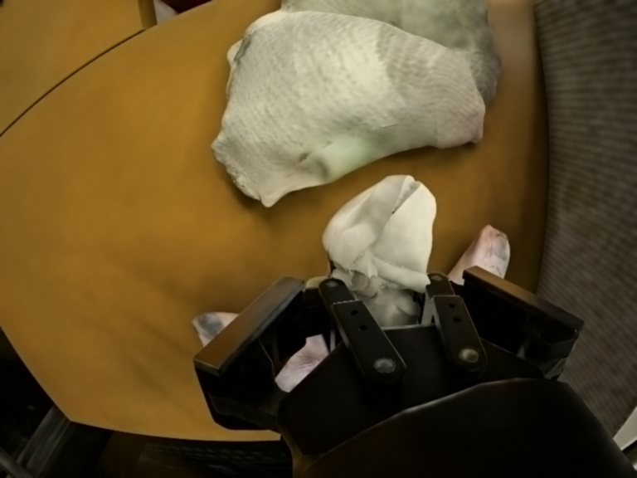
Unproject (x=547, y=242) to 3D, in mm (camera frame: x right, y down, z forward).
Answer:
(207, 3, 224)

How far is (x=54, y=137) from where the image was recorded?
7.77 inches

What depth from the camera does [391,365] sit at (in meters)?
0.07

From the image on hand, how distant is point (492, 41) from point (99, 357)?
507 millimetres

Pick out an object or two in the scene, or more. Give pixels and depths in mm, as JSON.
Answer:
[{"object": "pale towel", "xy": [404, 72], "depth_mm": 133}]

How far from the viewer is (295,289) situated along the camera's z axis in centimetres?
12.0

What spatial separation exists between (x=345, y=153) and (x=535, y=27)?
0.20 m

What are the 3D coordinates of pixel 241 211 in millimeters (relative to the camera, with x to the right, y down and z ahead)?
(-57, -21, 224)

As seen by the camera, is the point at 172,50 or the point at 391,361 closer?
the point at 391,361

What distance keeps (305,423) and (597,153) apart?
0.23 metres

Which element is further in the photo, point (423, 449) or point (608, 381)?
point (608, 381)

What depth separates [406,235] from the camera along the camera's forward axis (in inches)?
5.04

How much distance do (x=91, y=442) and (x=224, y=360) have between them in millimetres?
805

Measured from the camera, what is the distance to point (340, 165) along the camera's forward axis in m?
0.17

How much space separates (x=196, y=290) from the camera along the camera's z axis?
9.89 inches

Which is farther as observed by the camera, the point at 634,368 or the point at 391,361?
the point at 634,368

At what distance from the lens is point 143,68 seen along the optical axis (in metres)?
0.18

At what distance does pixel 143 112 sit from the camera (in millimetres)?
195
